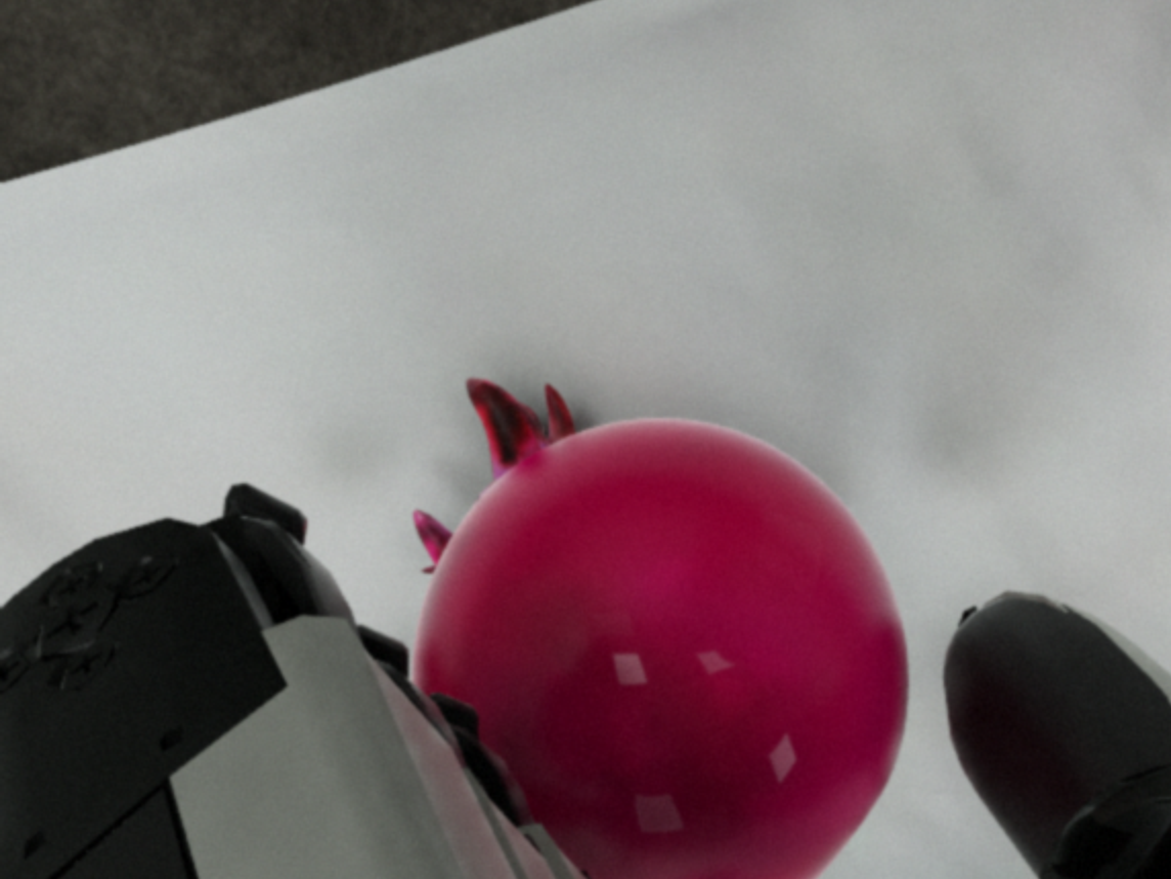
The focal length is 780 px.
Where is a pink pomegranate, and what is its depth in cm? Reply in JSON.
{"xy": [699, 630], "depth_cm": 9.4}
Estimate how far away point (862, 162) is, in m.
0.145
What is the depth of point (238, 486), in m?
0.055
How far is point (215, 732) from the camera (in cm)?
3.5
